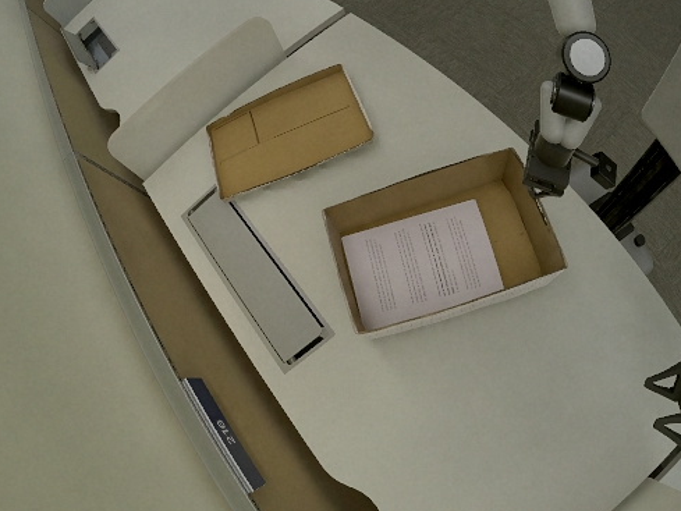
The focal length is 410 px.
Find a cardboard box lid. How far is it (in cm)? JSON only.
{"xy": [298, 141], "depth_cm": 94.8}
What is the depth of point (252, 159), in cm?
98.4
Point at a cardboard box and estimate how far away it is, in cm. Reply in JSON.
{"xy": [500, 181], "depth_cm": 76.2}
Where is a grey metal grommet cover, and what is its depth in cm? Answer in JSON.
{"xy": [261, 298], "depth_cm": 90.9}
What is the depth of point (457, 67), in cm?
160.9
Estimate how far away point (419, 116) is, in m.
0.859
